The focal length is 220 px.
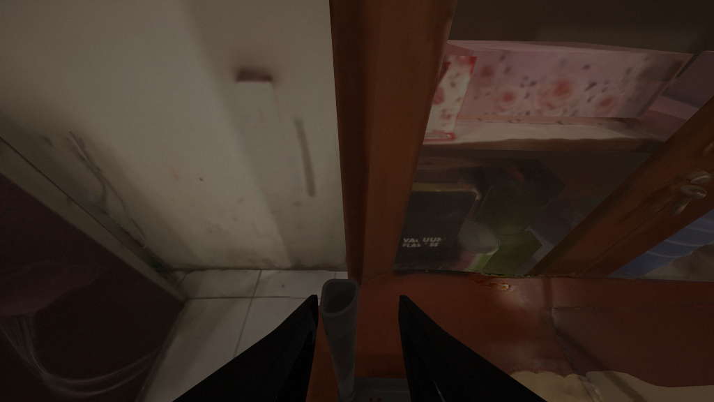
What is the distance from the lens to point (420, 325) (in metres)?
0.074

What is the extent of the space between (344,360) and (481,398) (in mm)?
91

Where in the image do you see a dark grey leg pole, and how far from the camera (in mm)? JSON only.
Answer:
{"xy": [334, 313], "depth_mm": 74}

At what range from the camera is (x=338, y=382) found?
0.159 meters

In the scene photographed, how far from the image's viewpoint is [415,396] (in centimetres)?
8.0

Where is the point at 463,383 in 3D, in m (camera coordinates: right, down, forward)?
(0.023, 0.040, 0.049)

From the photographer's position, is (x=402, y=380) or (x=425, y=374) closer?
(x=425, y=374)

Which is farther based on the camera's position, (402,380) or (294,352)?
(402,380)

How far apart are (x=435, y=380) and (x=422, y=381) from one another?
0.026 m

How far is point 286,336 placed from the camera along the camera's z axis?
68mm

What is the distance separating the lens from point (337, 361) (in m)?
0.115

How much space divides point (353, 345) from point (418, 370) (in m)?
0.037

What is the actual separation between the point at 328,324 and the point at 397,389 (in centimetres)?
23.0

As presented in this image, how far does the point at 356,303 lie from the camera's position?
8.1 cm

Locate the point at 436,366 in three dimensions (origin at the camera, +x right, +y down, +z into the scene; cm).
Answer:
(2.2, 4.5, 6.1)

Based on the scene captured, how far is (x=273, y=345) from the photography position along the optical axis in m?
0.062

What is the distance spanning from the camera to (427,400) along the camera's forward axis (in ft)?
0.254

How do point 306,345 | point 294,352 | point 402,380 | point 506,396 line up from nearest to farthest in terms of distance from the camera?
1. point 506,396
2. point 294,352
3. point 306,345
4. point 402,380
